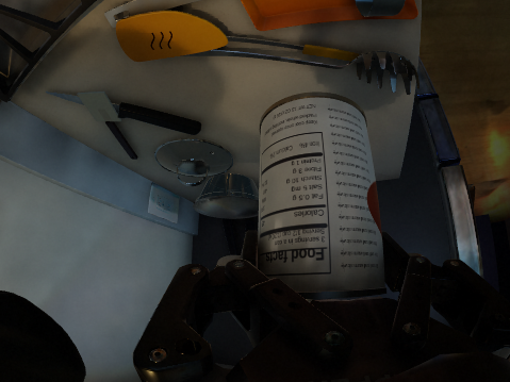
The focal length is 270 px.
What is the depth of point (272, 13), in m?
0.241
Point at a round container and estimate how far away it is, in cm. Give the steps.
Location: (223, 181)
Opposite edges: (203, 187), (256, 186)
Size in the image = sqrt((256 - 203)**2 + (187 - 186)**2) = 53 px
Actual size ~ 12.8 cm
Depth = focal length * actual size / size in the image = 270 * 12.8 / 53 = 65.2 cm
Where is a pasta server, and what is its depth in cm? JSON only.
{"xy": [380, 62], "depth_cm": 26.4}
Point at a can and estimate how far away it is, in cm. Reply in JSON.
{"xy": [332, 228], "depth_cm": 12.0}
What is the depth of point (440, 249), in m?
0.578
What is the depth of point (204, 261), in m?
0.805
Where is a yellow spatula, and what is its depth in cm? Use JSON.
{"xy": [169, 26], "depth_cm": 22.8}
